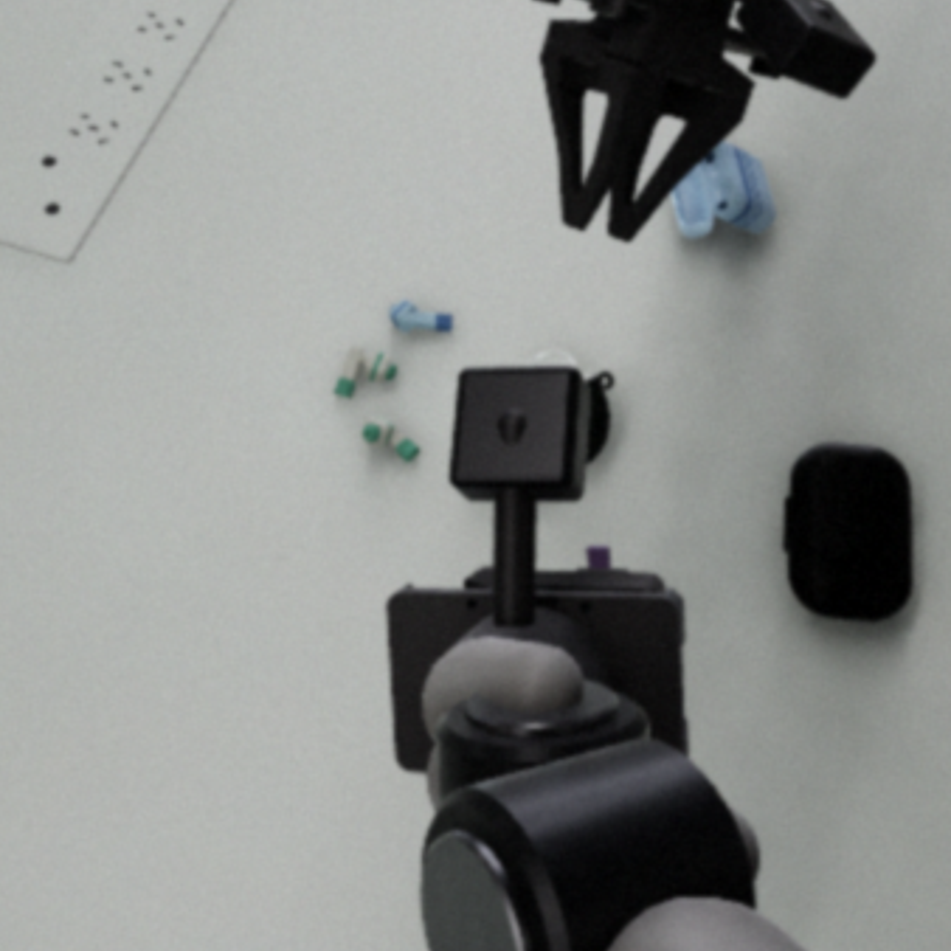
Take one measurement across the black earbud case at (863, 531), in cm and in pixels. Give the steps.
Real size ≈ 6.2 cm
Edge pixels: (782, 531), (914, 531)
Size in the image = 914 − 782 = 132 px
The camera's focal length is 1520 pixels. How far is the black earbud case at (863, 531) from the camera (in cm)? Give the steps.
Depth = focal length × real size ÷ size in the image = 1520 × 6.2 ÷ 132 = 71.4 cm
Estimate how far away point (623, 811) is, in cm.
33.9
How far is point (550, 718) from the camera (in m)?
0.396
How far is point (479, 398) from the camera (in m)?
0.498
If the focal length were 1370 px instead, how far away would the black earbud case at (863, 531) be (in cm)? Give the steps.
Depth = focal length × real size ÷ size in the image = 1370 × 6.2 ÷ 132 = 64.3 cm
